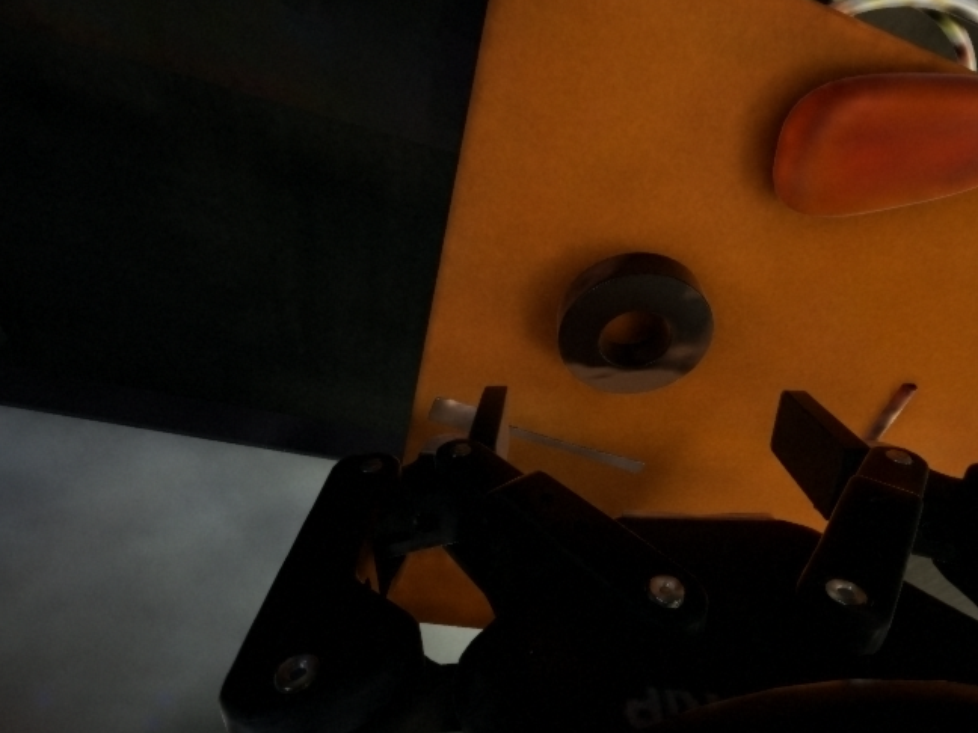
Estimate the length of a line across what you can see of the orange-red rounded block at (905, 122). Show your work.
True span ≈ 4.7 cm
Edge pixels: (898, 74), (919, 202)
Span in pixels = √((919 - 898)² + (202 - 74)²) = 130 px
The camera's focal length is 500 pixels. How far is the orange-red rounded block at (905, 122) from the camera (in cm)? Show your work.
Depth = focal length × true span / span in pixels = 500 × 4.7 / 130 = 18.1 cm
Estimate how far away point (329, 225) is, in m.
0.810
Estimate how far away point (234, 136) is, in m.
0.714
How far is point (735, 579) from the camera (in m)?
0.082
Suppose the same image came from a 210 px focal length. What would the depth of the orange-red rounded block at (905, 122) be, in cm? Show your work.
Depth = focal length × true span / span in pixels = 210 × 4.7 / 130 = 7.6 cm
